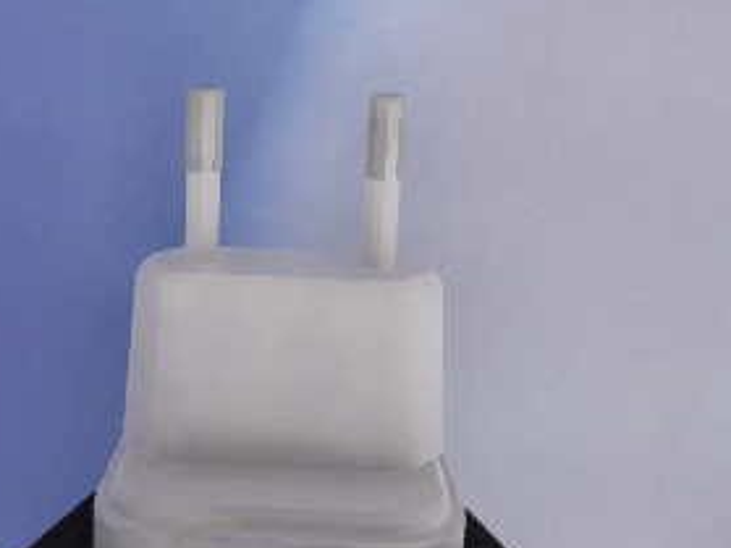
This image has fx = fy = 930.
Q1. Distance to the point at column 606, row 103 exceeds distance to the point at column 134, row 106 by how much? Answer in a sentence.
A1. The point at column 606, row 103 sits 3.1 centimeters further back.

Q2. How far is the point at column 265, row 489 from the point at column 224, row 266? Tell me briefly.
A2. About 2.3 centimeters apart.

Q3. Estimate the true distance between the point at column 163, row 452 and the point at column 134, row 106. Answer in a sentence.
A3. They're about 4.4 centimeters apart.

